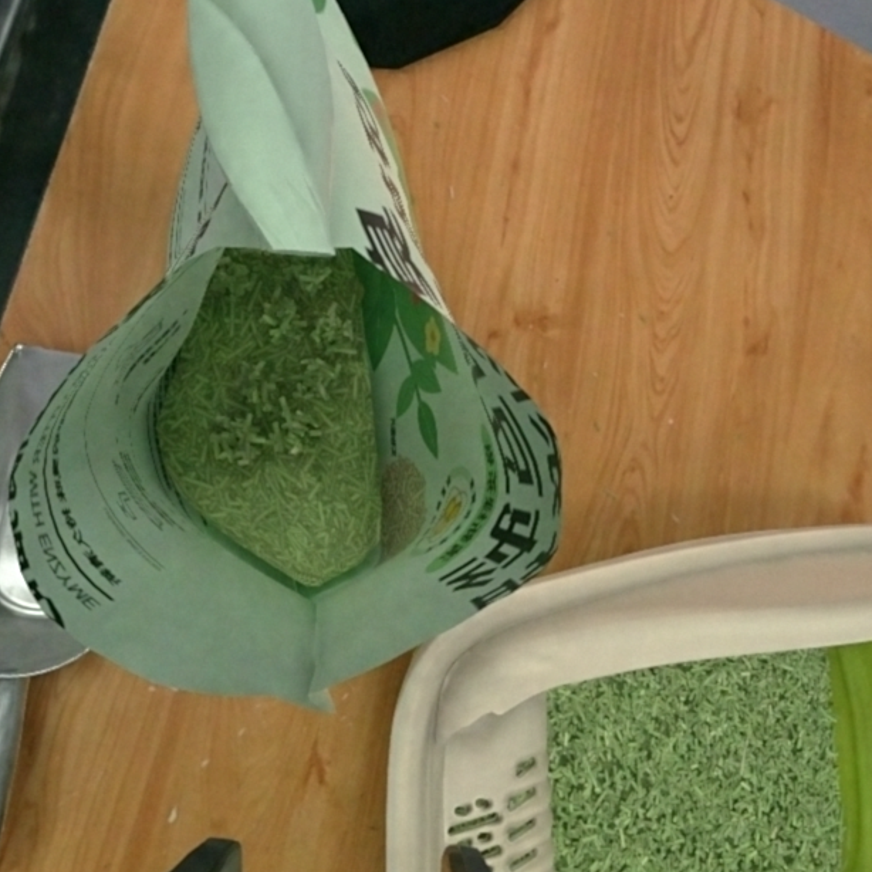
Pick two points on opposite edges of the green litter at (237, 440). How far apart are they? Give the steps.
Physical size ~ 2.0 cm
Edge pixels: (210, 443), (265, 438)
Size in the image = sqrt((265 - 210)**2 + (443 - 438)**2) = 55 px
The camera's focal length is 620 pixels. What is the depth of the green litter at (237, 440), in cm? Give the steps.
Distance = focal length * physical size / size in the image = 620 * 2.0 / 55 = 22.5 cm
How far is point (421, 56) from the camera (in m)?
0.386
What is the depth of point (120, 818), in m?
0.296
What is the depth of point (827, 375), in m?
0.469
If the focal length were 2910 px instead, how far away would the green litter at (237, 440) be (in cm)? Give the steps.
Distance = focal length * physical size / size in the image = 2910 * 2.0 / 55 = 105.8 cm
